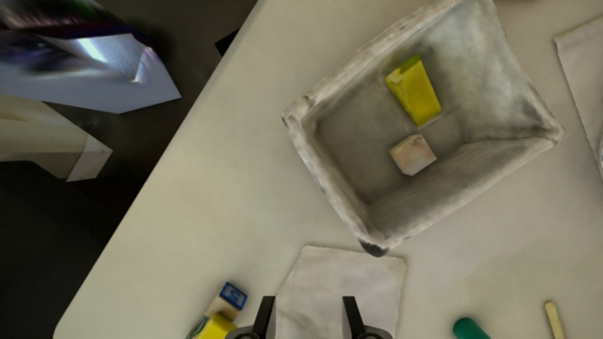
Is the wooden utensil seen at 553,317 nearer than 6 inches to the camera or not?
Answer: no
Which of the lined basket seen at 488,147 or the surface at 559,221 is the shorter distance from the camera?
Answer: lined basket seen at 488,147
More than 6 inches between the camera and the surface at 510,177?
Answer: yes
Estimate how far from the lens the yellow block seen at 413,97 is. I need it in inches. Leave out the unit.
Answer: 11.4
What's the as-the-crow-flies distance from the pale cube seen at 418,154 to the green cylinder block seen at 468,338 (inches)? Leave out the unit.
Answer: 7.7
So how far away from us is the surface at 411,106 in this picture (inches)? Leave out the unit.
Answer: 11.6
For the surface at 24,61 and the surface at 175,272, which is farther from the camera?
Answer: surface at 24,61
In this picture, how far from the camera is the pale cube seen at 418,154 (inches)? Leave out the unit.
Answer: 11.0
